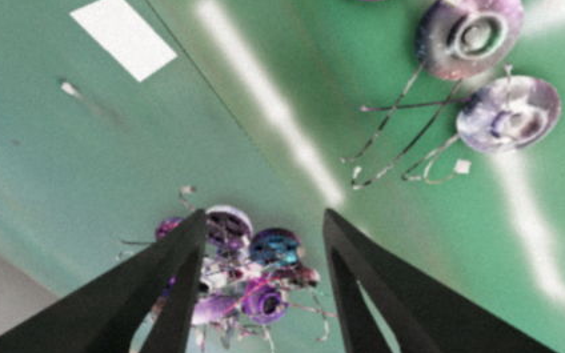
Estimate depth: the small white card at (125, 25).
The depth is 0.130m.
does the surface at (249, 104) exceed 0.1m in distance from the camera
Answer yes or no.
Yes
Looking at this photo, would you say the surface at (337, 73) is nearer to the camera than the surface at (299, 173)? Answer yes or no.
Yes
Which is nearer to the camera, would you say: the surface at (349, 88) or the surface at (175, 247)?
Pretty sure it's the surface at (175, 247).
